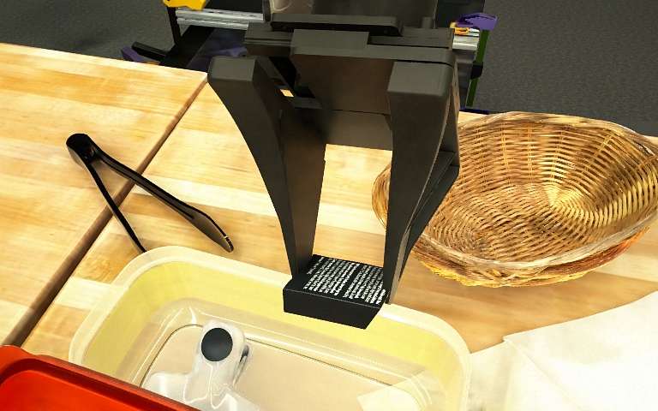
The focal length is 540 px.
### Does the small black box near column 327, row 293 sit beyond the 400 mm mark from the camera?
No.

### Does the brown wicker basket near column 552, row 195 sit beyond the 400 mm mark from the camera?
Yes.

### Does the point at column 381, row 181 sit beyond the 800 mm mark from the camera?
No.

